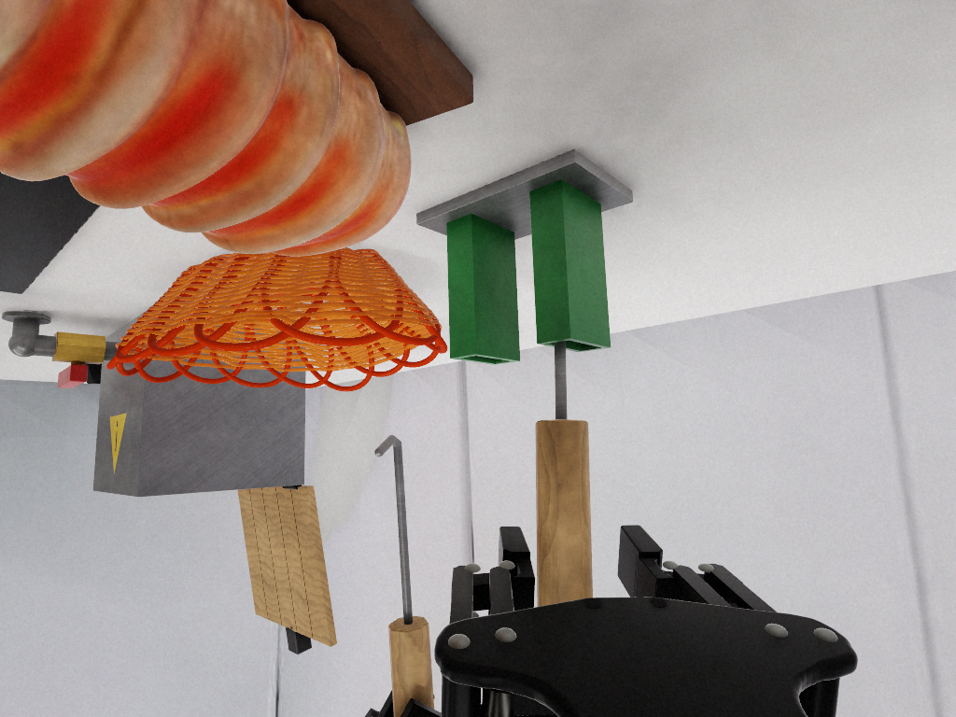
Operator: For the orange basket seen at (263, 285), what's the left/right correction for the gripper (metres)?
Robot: left by 0.116
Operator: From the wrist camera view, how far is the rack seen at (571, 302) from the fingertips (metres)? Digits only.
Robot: 0.084
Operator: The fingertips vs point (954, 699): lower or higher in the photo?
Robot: higher
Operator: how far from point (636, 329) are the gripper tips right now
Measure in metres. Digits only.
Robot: 0.345
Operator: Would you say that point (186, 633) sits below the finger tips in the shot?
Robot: yes
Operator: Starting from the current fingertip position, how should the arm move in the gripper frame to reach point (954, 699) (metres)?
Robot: right by 0.260, down by 0.153 and forward by 0.113
